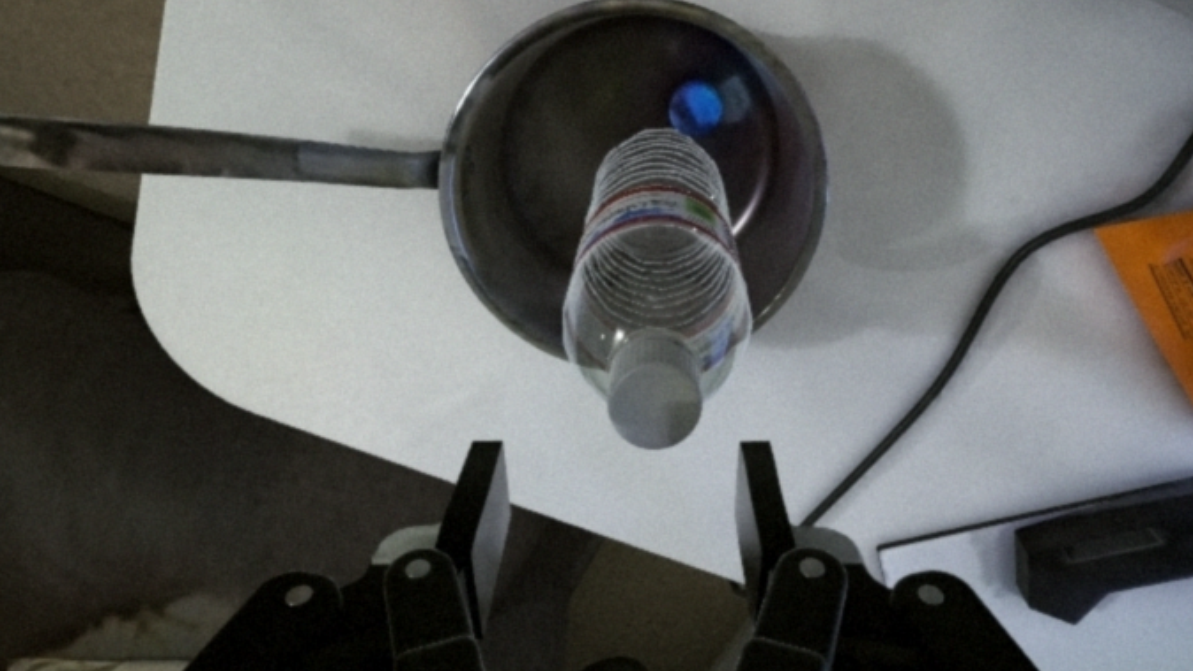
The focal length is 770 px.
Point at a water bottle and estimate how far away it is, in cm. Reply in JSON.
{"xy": [662, 241], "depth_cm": 23.8}
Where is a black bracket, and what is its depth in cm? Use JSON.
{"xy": [1071, 574], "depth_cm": 48.3}
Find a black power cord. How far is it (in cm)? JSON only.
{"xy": [993, 293], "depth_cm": 40.9}
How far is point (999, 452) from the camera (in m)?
0.469
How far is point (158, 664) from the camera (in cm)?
101.1
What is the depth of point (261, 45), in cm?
35.6
